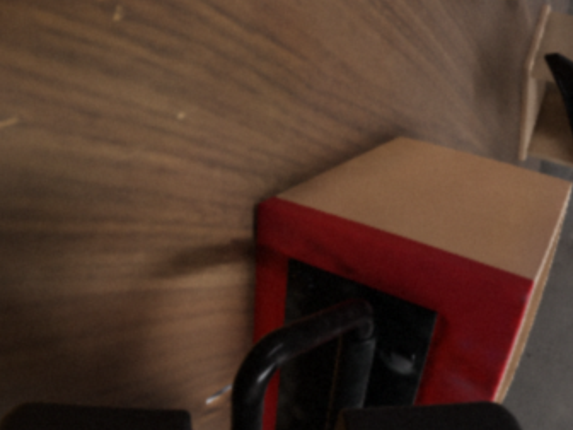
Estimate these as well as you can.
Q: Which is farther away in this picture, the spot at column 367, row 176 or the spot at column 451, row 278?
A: the spot at column 367, row 176
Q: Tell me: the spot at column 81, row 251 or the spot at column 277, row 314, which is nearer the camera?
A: the spot at column 81, row 251
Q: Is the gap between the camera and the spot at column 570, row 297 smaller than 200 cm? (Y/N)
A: Y
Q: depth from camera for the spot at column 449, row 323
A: 14.7 cm
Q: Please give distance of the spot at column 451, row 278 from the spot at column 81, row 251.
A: 9.7 cm
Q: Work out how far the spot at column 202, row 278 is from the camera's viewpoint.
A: 16.3 cm
